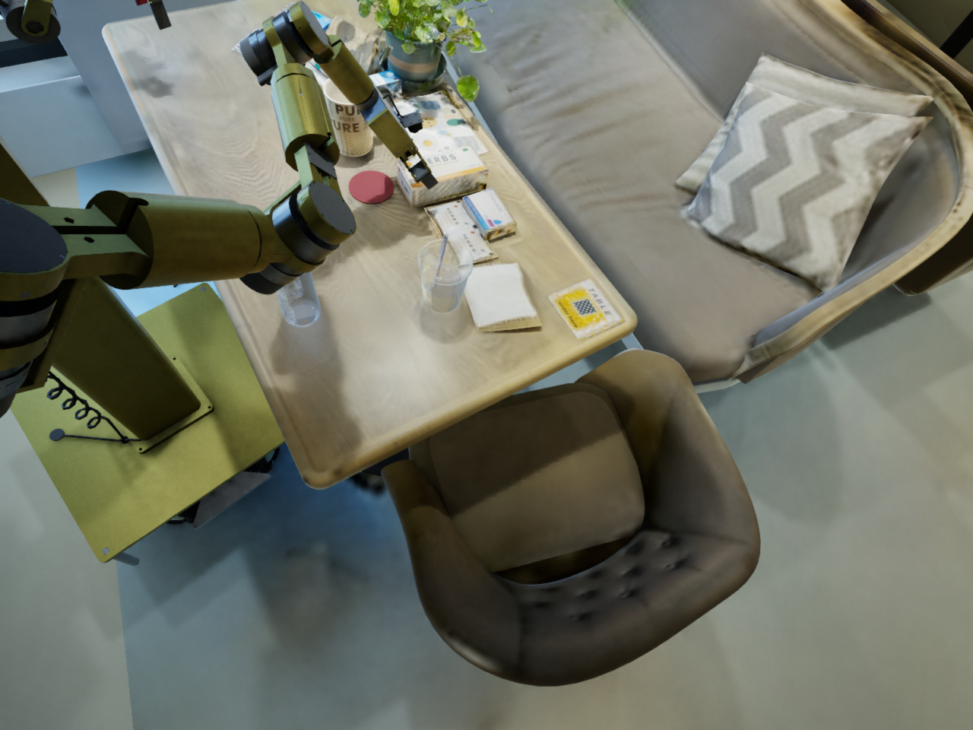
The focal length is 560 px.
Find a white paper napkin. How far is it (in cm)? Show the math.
Pixel: (499, 307)
Opposite edges: (469, 307), (526, 289)
Apparent size = sqrt((526 - 469)^2 + (307 - 289)^2) = 60 px
True size ≈ 11.3 cm
Distance = focal length * true size / apparent size = 560 * 11.3 / 60 = 105.5 cm
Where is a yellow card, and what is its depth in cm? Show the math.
Pixel: (586, 303)
Opposite edges: (569, 286), (601, 331)
Apparent size = sqrt((601 - 569)^2 + (331 - 286)^2) = 55 px
True size ≈ 10.9 cm
Distance = focal length * true size / apparent size = 560 * 10.9 / 55 = 111.0 cm
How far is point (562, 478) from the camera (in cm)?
111.9
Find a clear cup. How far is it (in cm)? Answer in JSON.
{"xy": [454, 265], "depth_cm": 90.3}
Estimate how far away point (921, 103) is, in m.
1.297
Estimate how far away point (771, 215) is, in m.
1.357
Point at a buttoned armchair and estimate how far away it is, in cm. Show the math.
Pixel: (663, 525)
Opposite edges: (421, 603), (728, 449)
Apparent size = sqrt((728 - 421)^2 + (603 - 449)^2) = 343 px
True size ≈ 60.4 cm
Distance = focal length * true size / apparent size = 560 * 60.4 / 343 = 98.6 cm
